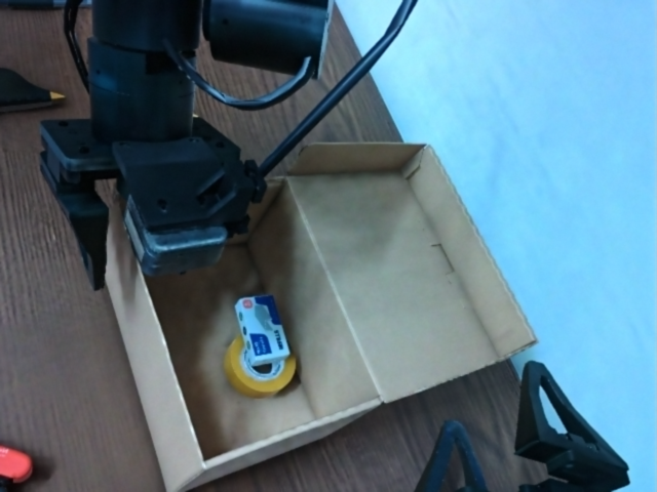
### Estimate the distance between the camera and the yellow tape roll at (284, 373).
480 millimeters

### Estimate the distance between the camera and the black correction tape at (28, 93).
513 millimeters

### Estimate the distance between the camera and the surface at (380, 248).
491 millimeters

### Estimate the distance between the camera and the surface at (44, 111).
528 millimeters

